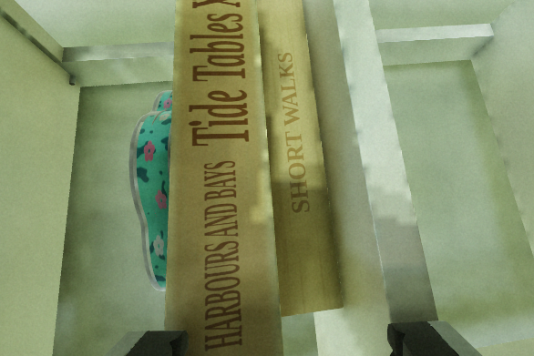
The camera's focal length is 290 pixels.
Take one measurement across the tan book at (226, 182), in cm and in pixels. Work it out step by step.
Actual size ≈ 4.0 cm
Edge pixels: (169, 187), (270, 179)
Size in the image = √((270 − 169)² + (187 − 179)²) = 101 px
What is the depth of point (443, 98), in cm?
37.2
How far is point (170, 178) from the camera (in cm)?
11.6
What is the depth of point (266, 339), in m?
0.100
